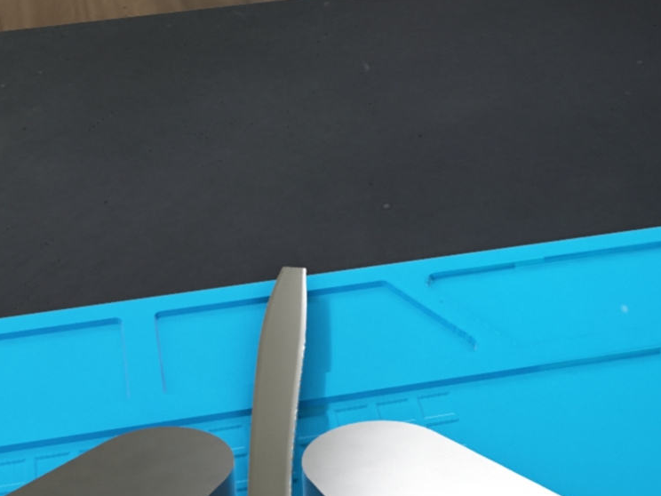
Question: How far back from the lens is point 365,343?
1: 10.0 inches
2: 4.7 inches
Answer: 1: 10.0 inches

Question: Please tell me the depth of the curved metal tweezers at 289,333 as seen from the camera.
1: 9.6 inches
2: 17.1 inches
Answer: 1: 9.6 inches

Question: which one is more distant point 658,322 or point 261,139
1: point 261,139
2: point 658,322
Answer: 1: point 261,139

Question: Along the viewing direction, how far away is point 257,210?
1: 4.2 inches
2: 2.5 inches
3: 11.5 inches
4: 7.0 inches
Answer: 3: 11.5 inches

